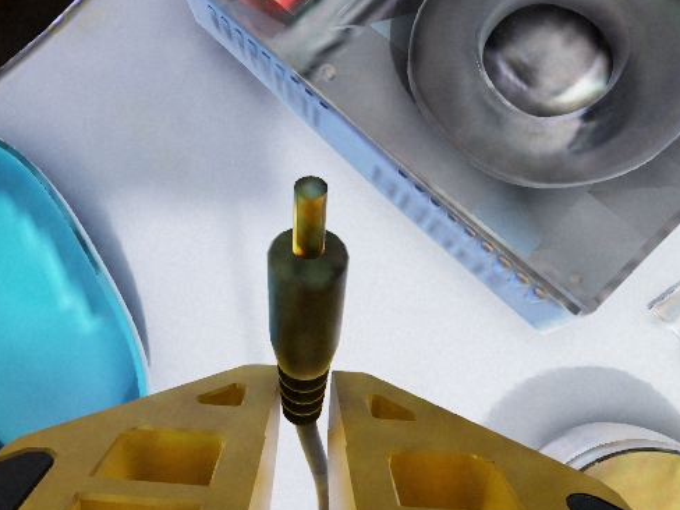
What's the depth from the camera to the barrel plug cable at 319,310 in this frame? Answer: ~2.9 in.
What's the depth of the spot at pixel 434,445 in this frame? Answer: ~3.0 in.
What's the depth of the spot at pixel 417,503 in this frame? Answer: ~3.1 in.
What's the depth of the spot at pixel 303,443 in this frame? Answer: ~4.0 in.
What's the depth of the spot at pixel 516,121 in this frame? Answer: ~6.4 in.
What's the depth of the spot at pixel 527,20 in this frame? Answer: ~6.8 in.
